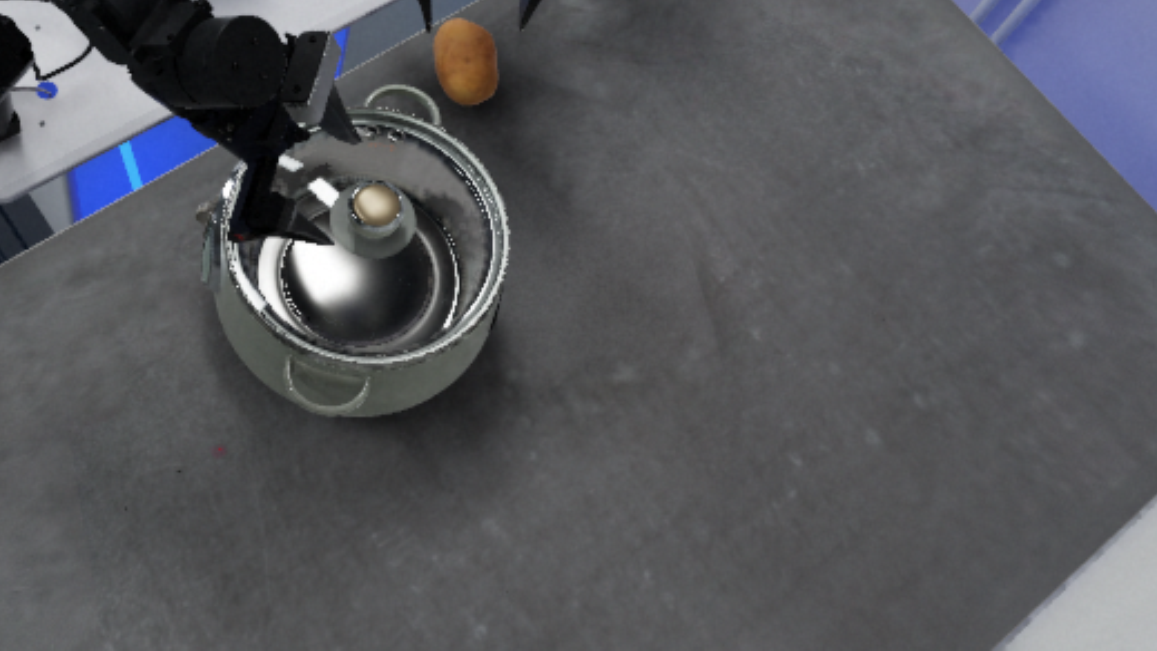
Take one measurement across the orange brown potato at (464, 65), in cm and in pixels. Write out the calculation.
Physical size: about 8.4 cm
Opposite edges: (464, 20), (464, 104)
Size in pixels = 104 - 20 = 84 px
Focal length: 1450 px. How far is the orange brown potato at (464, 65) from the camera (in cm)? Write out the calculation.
Distance from the camera = focal length * physical size / size in pixels = 1450 * 8.4 / 84 = 145.0 cm
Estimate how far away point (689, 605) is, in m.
1.231
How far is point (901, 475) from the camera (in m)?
1.314
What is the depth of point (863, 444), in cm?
132.3
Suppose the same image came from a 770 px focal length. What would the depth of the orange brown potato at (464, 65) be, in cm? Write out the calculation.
Distance from the camera = focal length * physical size / size in pixels = 770 * 8.4 / 84 = 77.0 cm
